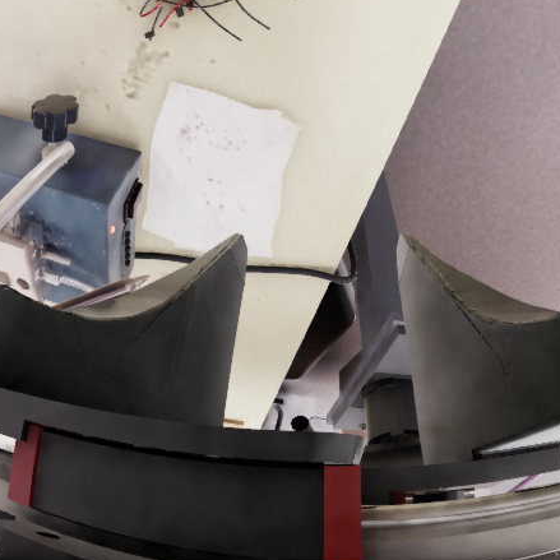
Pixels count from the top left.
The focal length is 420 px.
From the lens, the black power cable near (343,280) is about 32.9 centimeters away.
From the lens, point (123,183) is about 23.8 centimeters away.
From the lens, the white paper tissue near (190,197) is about 28.9 centimeters away.
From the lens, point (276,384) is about 47.9 centimeters away.
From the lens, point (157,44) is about 21.4 centimeters away.
